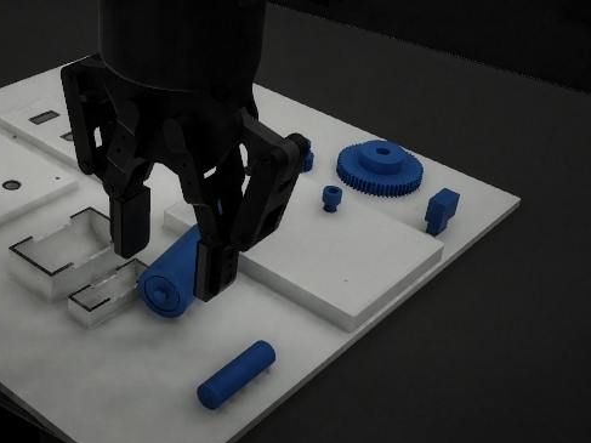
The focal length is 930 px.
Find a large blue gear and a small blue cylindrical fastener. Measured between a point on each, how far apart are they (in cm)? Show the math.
Large blue gear: pixel (385, 166), depth ≈ 66.7 cm
Small blue cylindrical fastener: pixel (333, 193), depth ≈ 61.0 cm
Difference in the image plane ≈ 5.0 cm
Depth difference = 66.7 - 61.0 = 5.7 cm
Distance = √(difference in the image plane² + depth difference²) = √(5.0² + 5.7²) = 7.6 cm
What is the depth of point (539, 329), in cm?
56.4
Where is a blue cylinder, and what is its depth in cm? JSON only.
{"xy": [211, 397], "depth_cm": 47.7}
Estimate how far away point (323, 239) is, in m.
0.592
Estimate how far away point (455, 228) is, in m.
0.637
